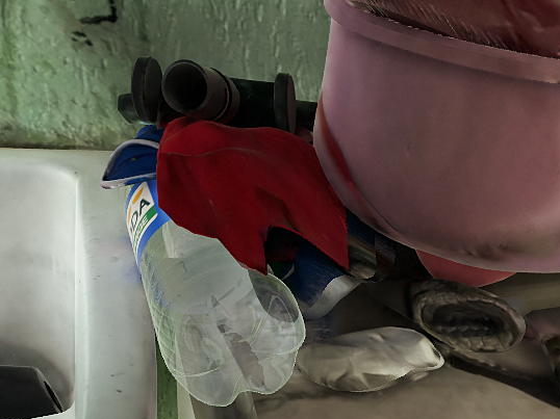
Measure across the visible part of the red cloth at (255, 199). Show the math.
Physical span ≈ 12.5 cm
Endpoints: (157, 187), (345, 211)
Span in pixels = √((345 − 157)² + (211 − 187)²) = 190 px
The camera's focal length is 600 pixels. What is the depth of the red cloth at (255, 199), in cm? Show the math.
Depth = focal length × physical span / span in pixels = 600 × 12.5 / 190 = 39.5 cm
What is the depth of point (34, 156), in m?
0.595
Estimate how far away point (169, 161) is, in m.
0.357
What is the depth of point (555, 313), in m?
0.503
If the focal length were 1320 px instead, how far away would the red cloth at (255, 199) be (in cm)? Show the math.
Depth = focal length × physical span / span in pixels = 1320 × 12.5 / 190 = 86.8 cm
